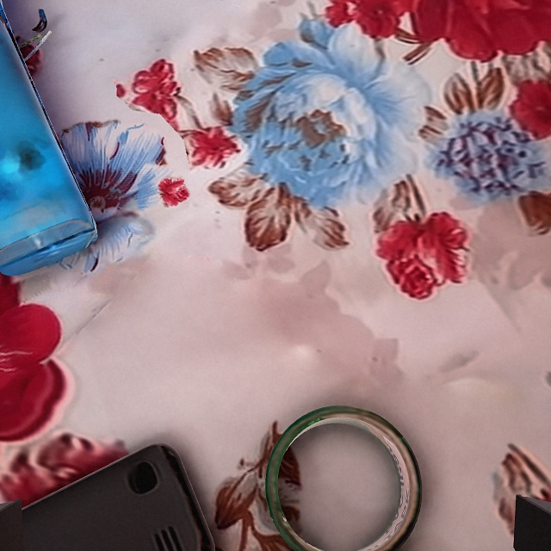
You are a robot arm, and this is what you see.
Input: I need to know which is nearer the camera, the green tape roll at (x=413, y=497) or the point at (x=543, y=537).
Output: the point at (x=543, y=537)
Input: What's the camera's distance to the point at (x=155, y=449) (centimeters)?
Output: 21.8 cm
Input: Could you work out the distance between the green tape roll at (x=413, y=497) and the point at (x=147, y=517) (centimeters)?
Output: 8.7 cm
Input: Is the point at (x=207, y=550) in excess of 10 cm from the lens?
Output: yes
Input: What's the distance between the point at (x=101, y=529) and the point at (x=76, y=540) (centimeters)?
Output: 0.8 cm
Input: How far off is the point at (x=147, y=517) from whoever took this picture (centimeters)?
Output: 21.0 cm
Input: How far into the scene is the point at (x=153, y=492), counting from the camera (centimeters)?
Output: 21.3 cm
